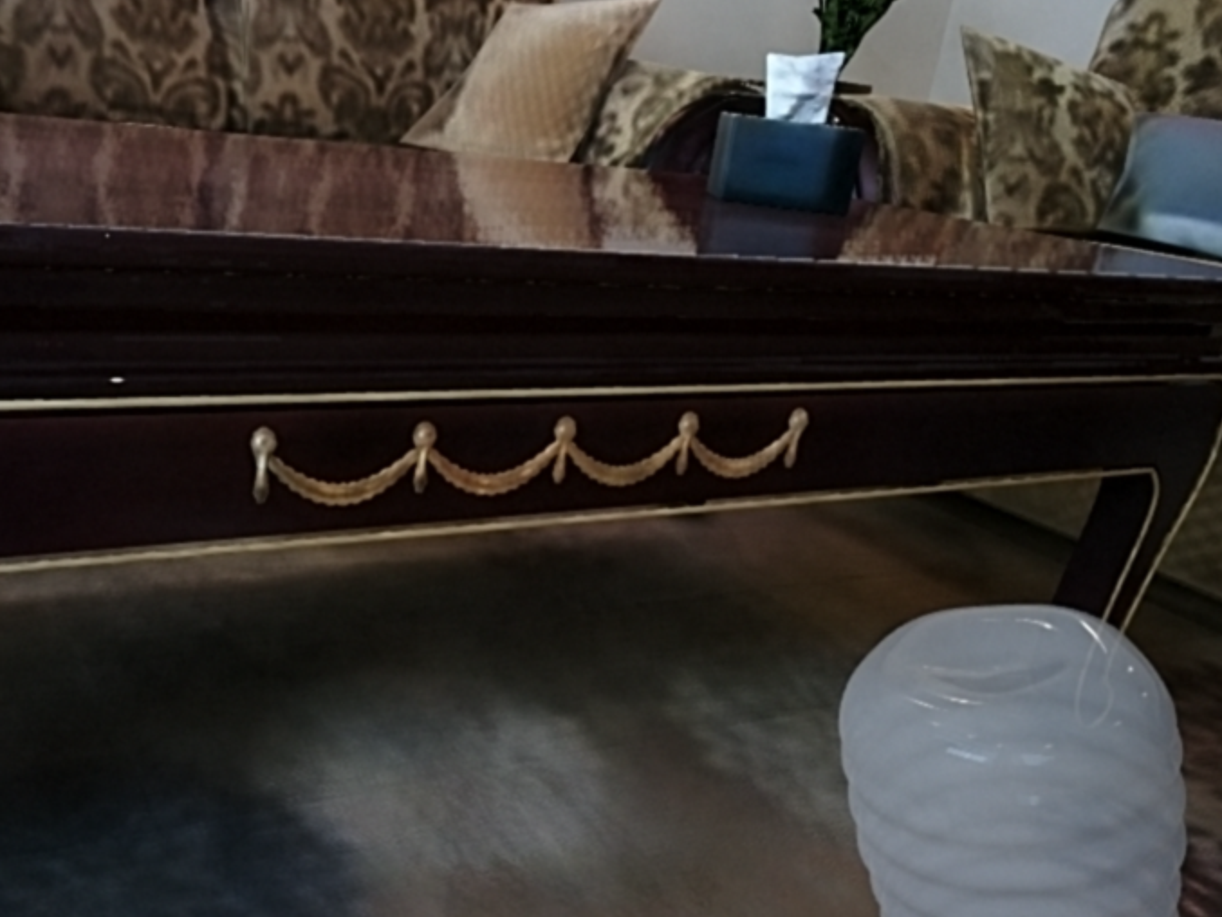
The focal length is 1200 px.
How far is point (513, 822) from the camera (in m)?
1.067
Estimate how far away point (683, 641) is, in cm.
146.8
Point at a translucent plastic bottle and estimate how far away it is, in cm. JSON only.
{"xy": [973, 775], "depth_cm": 19.5}
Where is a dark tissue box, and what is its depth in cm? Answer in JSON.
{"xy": [800, 179], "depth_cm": 130.7}
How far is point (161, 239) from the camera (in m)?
0.629
